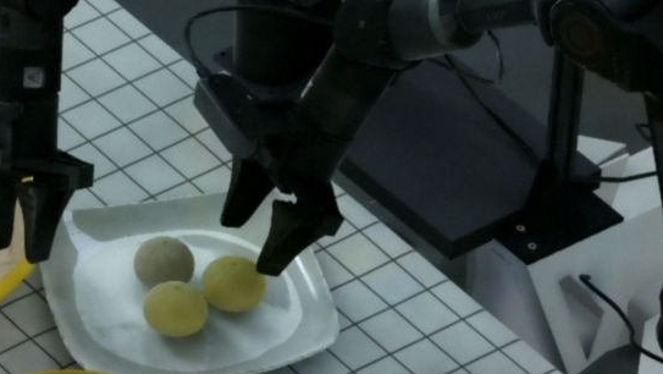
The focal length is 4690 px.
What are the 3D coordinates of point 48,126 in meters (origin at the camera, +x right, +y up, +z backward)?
(-0.232, 0.050, -3.849)

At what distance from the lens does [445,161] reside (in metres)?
4.15

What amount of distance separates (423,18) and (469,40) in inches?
1.64

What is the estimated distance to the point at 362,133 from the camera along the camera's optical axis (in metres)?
4.17

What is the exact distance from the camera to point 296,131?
12.712 feet

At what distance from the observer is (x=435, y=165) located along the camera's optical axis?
414.4cm

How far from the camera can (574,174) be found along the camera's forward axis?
4.14 metres

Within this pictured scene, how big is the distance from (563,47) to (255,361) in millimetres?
431

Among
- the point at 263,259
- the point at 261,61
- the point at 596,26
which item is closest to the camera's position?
the point at 596,26

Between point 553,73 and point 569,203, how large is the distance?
13.2 cm

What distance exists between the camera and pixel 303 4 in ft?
13.62

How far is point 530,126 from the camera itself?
13.762 feet

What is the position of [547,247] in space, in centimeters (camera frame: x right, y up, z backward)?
(18.8, -5.3, -408.5)

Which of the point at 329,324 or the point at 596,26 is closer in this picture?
the point at 596,26

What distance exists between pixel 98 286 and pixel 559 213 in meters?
0.41

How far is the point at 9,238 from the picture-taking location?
3912 millimetres
